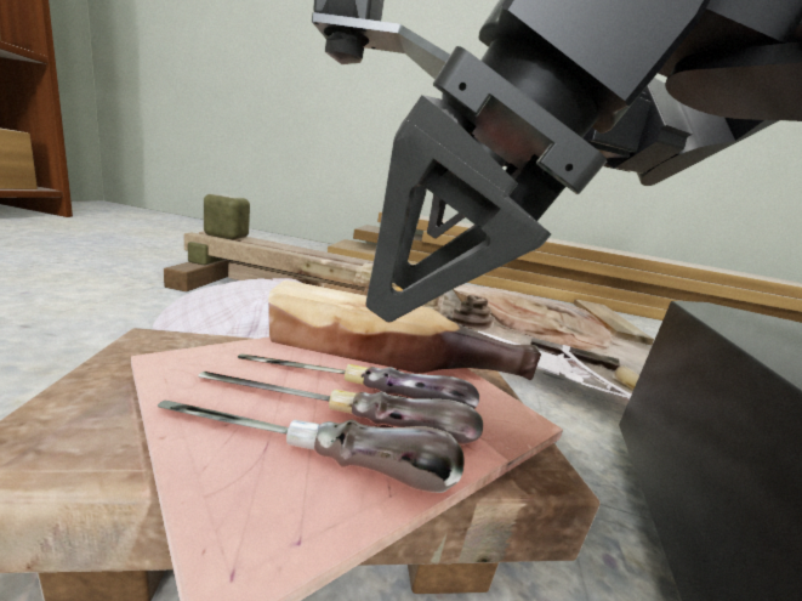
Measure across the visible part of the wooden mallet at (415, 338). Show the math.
Actual size ~ 30.1 cm
Opposite edges: (268, 309), (537, 363)
Size in pixels = sqrt((537 - 268)**2 + (363 - 309)**2) = 274 px
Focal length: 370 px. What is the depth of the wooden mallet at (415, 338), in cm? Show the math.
Depth = focal length * actual size / size in pixels = 370 * 30.1 / 274 = 40.6 cm
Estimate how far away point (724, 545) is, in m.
0.288
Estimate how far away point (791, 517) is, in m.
0.238
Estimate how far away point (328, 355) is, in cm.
41.4
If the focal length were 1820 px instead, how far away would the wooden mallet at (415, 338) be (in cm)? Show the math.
Depth = focal length * actual size / size in pixels = 1820 * 30.1 / 274 = 199.9 cm
